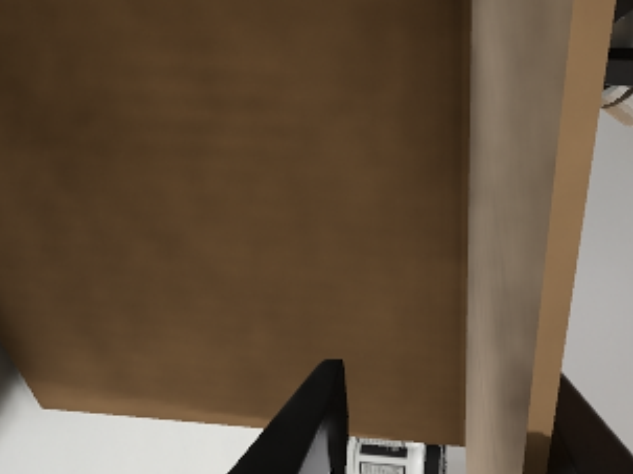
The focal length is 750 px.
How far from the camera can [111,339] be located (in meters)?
0.252

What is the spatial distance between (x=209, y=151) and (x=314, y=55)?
0.040 m

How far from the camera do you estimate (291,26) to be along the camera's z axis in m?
0.158

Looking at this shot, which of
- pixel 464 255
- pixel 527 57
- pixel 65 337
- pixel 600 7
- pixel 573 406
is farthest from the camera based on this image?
pixel 65 337

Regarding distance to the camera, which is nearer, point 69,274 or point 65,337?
point 69,274

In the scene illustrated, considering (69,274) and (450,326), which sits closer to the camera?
(450,326)

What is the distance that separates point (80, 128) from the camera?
192 mm

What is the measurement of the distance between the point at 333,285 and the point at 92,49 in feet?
0.279

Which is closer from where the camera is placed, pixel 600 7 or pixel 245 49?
pixel 600 7

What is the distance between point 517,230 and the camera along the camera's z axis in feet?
0.256

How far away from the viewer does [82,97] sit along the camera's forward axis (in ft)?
0.608

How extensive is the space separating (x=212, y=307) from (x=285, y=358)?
0.028 meters

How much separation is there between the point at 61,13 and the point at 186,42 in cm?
2.7

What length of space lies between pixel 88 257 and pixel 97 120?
51 mm

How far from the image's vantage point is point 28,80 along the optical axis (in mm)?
186

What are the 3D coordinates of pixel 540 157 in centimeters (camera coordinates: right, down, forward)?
(1.8, -0.6, 5.9)

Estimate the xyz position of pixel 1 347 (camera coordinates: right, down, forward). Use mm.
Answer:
(-100, 35, 268)

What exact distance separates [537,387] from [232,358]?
183 millimetres

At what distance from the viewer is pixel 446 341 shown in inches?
8.59

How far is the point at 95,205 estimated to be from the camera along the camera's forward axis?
211mm

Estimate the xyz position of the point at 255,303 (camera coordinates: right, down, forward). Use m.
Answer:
(-0.016, 0.019, 0.225)

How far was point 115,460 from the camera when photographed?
0.349 m

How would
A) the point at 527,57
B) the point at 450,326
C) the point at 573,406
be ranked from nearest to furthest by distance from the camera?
1. the point at 527,57
2. the point at 573,406
3. the point at 450,326
